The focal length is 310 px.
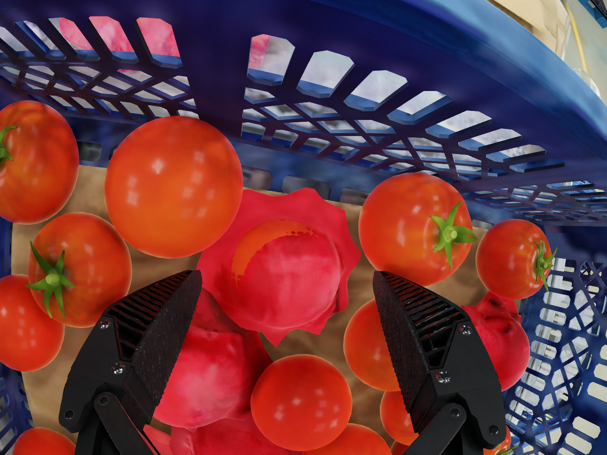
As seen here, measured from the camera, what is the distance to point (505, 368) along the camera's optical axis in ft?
0.548

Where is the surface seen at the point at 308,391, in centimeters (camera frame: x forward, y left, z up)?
(14.2, -0.2, -8.5)

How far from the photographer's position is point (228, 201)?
132mm

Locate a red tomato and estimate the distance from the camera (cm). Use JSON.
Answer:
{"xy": [295, 409], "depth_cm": 13.7}

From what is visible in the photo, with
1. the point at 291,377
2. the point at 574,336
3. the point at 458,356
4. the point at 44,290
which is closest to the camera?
the point at 458,356

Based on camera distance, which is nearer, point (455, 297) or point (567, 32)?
point (455, 297)

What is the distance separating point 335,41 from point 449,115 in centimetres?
5.0

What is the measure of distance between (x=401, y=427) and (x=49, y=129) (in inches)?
10.42

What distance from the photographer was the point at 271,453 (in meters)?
0.154

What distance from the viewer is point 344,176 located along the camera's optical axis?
7.86 inches

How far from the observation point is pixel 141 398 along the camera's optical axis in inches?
3.29

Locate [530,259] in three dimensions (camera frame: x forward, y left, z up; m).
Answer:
(0.163, -0.150, -0.022)

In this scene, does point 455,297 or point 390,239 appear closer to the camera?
point 390,239

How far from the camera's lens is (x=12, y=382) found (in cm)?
14.6

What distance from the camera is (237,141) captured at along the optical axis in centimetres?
18.2

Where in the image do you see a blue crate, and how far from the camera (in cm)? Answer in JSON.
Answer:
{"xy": [462, 54], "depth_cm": 5.7}

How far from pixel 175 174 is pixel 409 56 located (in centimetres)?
9.5

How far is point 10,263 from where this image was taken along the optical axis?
14.9 centimetres

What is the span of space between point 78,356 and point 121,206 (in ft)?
0.209
